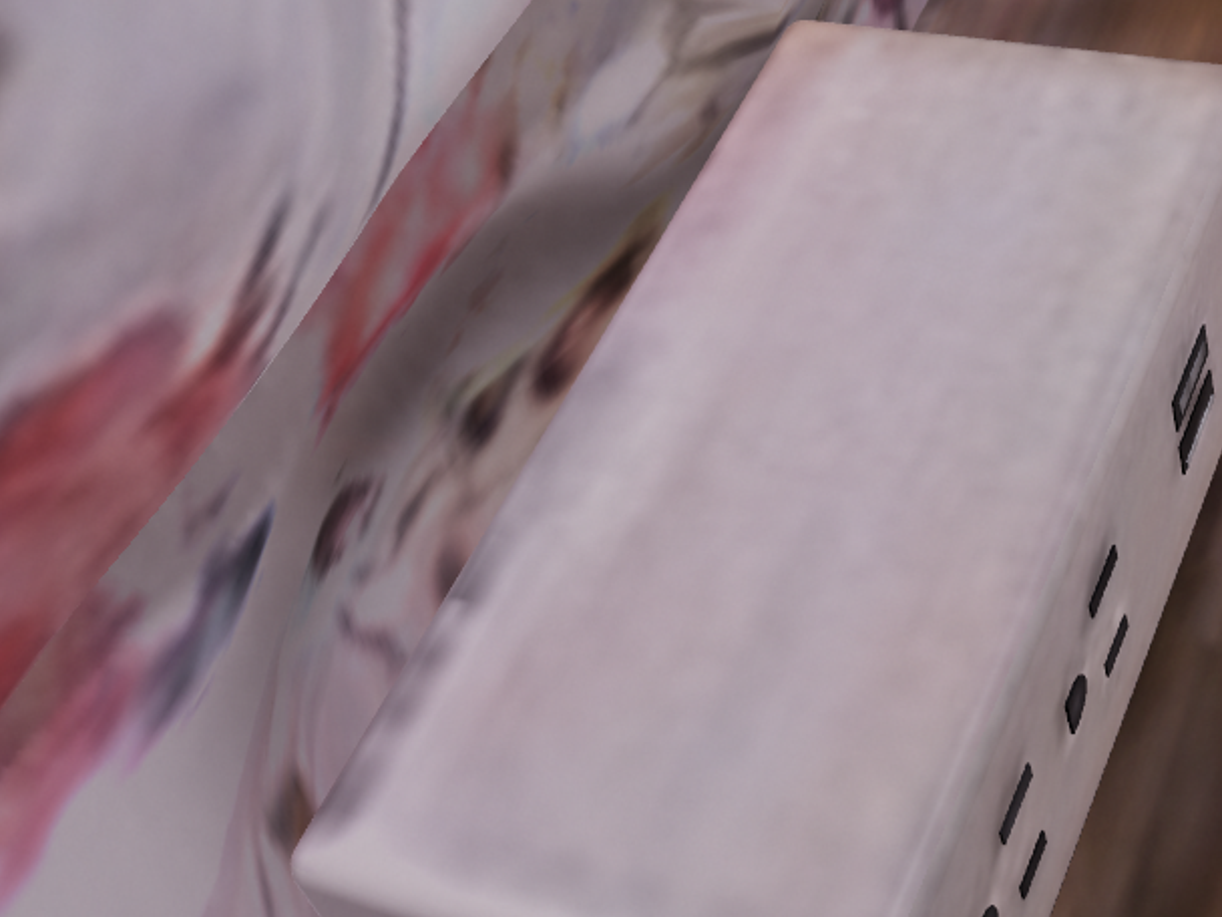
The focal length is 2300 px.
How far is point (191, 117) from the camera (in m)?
0.220
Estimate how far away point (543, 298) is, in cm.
38.5
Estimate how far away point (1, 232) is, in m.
0.206
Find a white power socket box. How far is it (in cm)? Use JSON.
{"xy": [728, 700], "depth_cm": 24.4}
